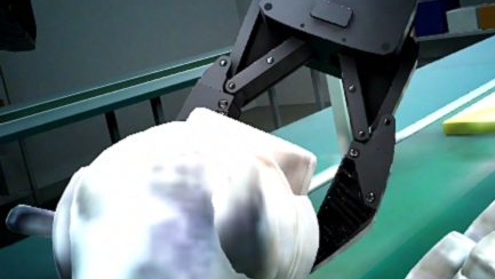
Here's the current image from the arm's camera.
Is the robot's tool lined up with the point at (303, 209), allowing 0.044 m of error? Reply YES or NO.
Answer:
NO.
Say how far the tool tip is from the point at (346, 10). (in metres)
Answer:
~0.218 m.
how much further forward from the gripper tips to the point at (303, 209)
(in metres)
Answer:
~0.113 m.
